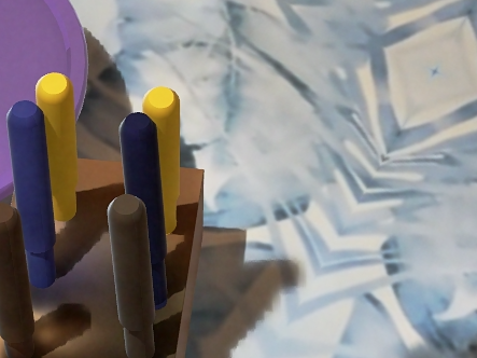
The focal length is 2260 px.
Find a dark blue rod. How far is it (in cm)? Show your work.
Pixel: (34, 173)
Endpoints: (15, 196), (51, 192)
Apparent span = √((51 − 15)² + (196 − 192)²) = 36 px
True span ≈ 1.5 cm
Distance from the camera = focal length × true span / apparent span = 2260 × 1.5 / 36 = 94.2 cm
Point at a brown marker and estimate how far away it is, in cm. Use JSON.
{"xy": [0, 244], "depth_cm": 87.1}
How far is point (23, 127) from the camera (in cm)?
88.8
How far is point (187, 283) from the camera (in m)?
0.97
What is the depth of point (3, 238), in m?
0.87
